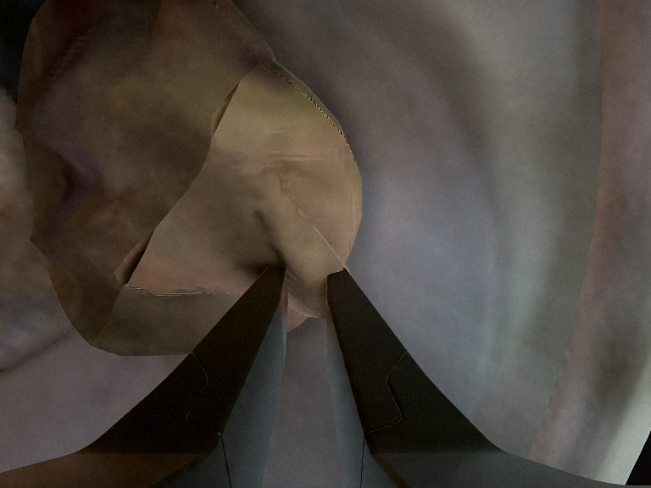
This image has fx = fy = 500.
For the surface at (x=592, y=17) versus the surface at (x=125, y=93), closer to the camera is the surface at (x=592, y=17).
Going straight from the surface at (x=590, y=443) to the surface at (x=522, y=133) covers 0.06 metres.
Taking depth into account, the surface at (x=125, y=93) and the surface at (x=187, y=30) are 0.02 metres apart.
